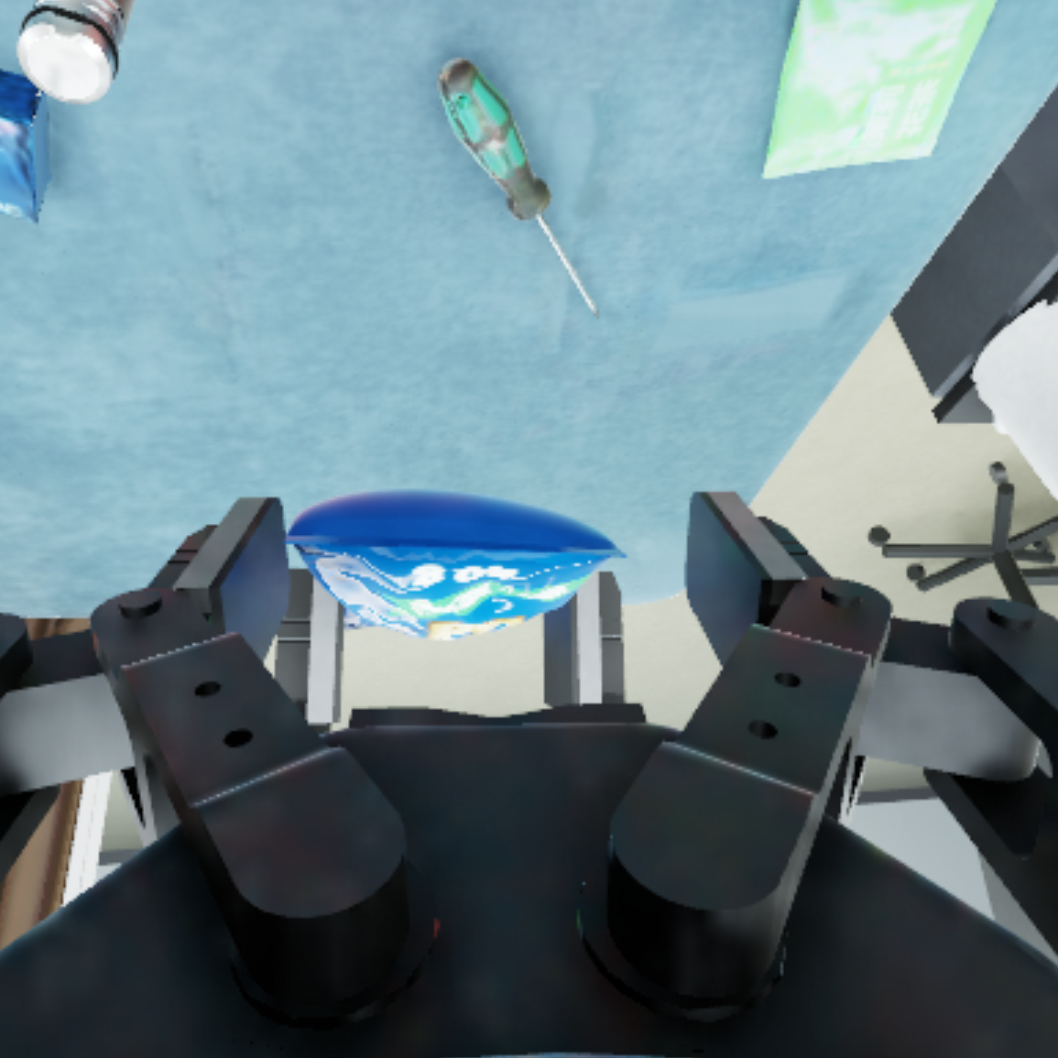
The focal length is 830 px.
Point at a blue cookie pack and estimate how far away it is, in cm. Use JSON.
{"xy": [430, 572], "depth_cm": 13.4}
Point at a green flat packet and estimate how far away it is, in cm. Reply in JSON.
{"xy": [919, 42], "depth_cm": 36.7}
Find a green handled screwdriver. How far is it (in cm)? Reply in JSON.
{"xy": [471, 122], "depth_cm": 36.2}
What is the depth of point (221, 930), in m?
0.06
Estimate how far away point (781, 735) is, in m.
0.07
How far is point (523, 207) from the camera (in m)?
0.41
